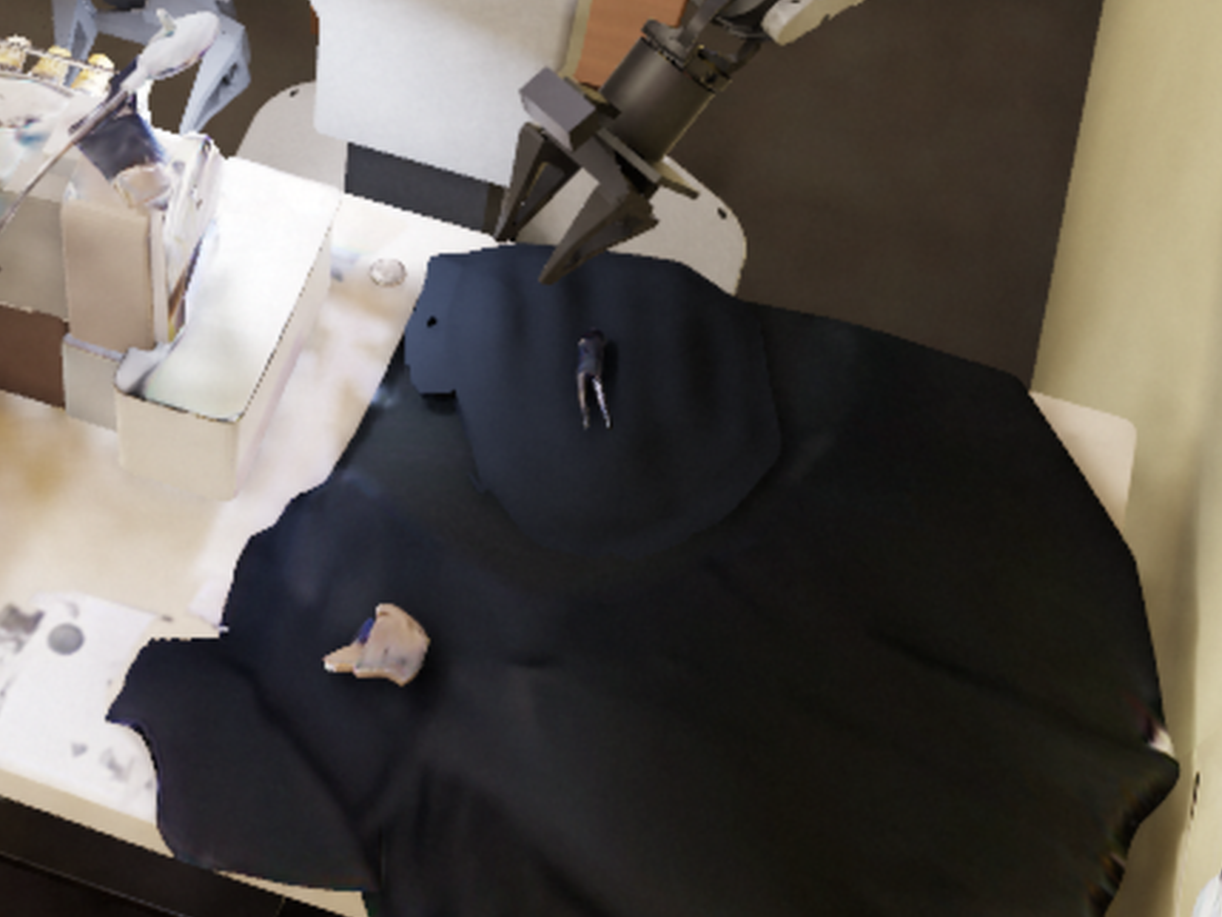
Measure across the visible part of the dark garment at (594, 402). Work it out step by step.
Actual size ~ 23.4 cm
Endpoints: (413, 385), (777, 421)
Apparent size = sqrt((777 - 413)**2 + (421 - 385)**2) = 366 px
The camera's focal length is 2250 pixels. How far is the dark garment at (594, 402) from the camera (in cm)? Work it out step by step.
Depth = focal length * actual size / apparent size = 2250 * 23.4 / 366 = 143.9 cm
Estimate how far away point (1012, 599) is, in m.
1.377
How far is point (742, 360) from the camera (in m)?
1.474
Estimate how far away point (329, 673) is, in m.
1.344
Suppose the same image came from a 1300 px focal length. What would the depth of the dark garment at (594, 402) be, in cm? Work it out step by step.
Depth = focal length * actual size / apparent size = 1300 * 23.4 / 366 = 83.1 cm
